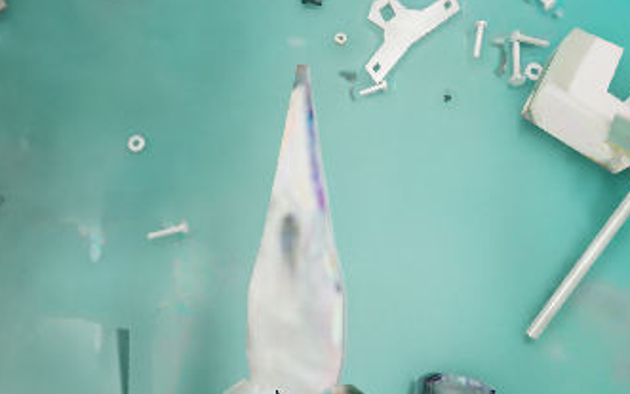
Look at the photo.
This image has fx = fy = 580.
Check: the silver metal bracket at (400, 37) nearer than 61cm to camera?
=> Yes
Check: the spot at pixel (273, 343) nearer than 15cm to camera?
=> Yes
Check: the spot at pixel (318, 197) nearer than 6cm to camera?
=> No
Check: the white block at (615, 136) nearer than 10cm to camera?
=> No
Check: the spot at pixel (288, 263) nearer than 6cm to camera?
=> No
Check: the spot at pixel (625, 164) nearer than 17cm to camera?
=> No
